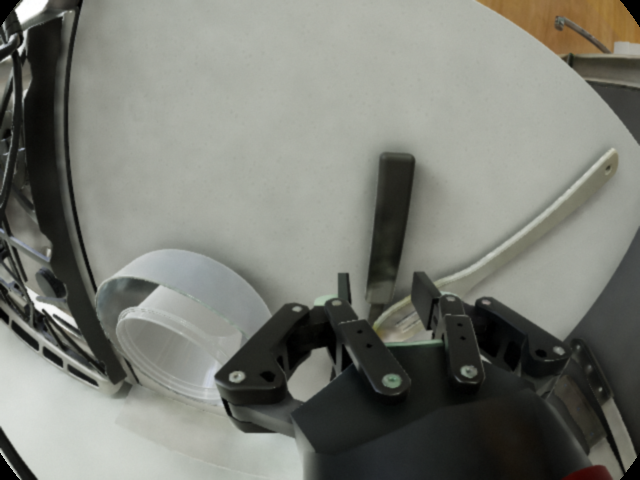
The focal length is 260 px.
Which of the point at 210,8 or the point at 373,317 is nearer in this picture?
the point at 210,8

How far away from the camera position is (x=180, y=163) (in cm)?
17.7

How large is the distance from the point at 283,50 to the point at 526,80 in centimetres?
17.4

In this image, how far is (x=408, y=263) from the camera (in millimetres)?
208

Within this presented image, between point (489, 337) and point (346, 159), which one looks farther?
point (346, 159)

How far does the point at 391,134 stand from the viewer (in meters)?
0.160

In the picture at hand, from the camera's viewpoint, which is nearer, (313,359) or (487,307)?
(487,307)

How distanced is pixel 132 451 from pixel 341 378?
52.0 cm

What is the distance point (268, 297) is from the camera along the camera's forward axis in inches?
9.24

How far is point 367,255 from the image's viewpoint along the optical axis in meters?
0.206

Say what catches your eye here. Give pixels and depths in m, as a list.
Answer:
- knife [579, 352]: 0.213 m
- slotted utensil [455, 283]: 0.202 m
- black spatula [397, 197]: 0.166 m

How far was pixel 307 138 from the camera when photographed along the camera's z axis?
0.543 ft

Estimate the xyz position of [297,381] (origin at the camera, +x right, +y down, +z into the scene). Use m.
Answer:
(-0.029, 0.181, 0.305)

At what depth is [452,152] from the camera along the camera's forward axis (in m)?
0.162

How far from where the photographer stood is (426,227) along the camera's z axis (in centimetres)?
19.1

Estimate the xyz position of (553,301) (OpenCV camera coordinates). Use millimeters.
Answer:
(278, 73, 223)

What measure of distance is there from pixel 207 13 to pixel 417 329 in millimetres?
314

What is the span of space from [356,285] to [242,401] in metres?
0.161
